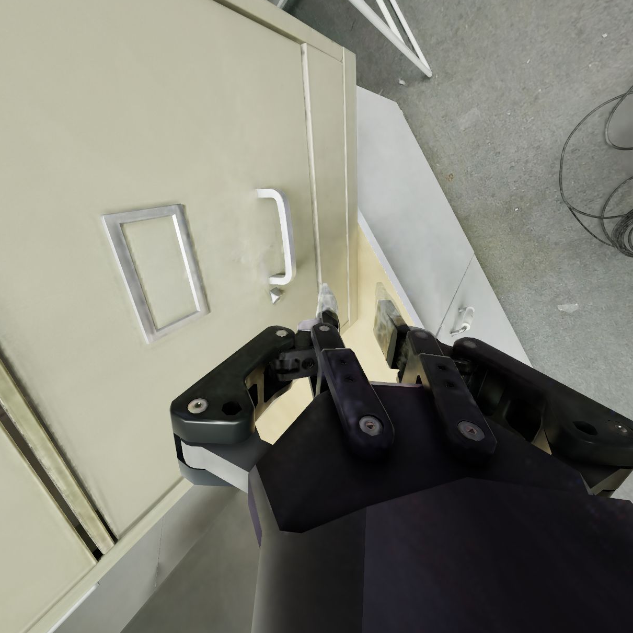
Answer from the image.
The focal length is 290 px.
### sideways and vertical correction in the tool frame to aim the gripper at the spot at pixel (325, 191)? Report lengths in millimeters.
left by 1 millimeter / up by 48 millimeters

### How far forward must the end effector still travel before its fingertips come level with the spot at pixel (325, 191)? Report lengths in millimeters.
approx. 222 millimeters

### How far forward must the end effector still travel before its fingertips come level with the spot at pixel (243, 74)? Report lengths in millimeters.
approx. 124 millimeters

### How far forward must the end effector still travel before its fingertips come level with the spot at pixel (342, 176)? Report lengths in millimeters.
approx. 266 millimeters

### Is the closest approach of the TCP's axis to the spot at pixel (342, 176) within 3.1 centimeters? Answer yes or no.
no

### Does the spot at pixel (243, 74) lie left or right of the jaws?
left

